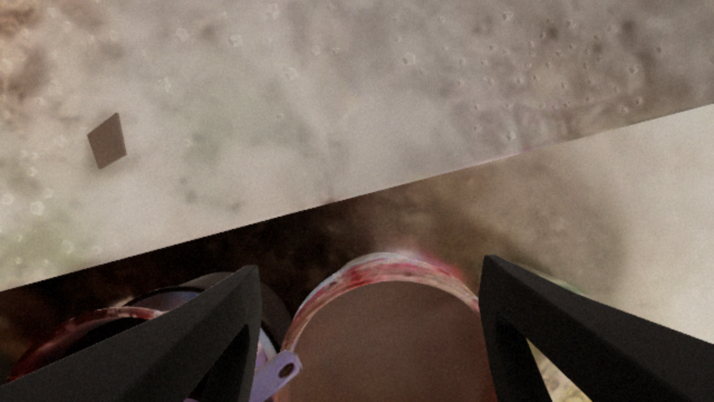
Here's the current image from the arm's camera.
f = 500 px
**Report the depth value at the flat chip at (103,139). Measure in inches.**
9.8 inches.

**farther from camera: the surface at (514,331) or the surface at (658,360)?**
The surface at (514,331).

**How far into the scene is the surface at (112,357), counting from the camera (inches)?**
2.6 inches.

